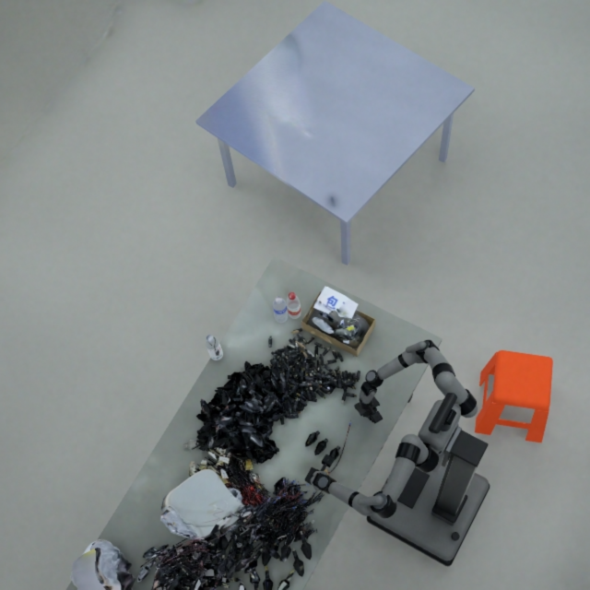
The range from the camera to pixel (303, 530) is 4.1 m.
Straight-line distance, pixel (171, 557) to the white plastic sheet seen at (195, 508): 0.2 m.
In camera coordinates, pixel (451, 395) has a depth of 3.6 m.
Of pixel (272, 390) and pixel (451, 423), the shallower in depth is pixel (451, 423).
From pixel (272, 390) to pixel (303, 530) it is 0.7 m.
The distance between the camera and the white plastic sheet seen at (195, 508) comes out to 4.1 m.
